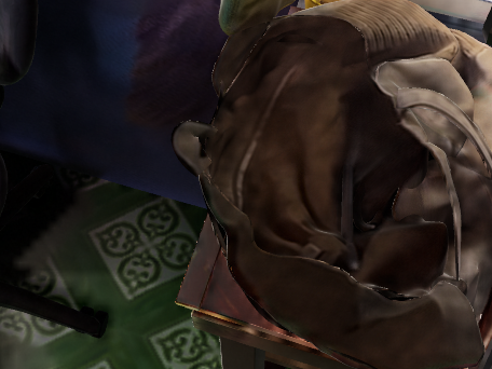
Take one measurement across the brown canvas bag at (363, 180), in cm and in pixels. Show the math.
Real size ≈ 30.7 cm
Endpoints: (281, 328), (448, 28)
Apparent size = √((448 − 281)² + (328 − 28)²) = 343 px
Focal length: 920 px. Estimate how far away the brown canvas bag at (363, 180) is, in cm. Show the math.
Distance from the camera = focal length × real size / apparent size = 920 × 30.7 / 343 = 82.3 cm
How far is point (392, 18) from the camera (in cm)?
82.4
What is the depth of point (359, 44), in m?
0.808
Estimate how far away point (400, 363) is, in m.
0.705
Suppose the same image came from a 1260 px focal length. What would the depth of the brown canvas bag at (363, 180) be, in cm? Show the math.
Distance from the camera = focal length × real size / apparent size = 1260 × 30.7 / 343 = 112.8 cm
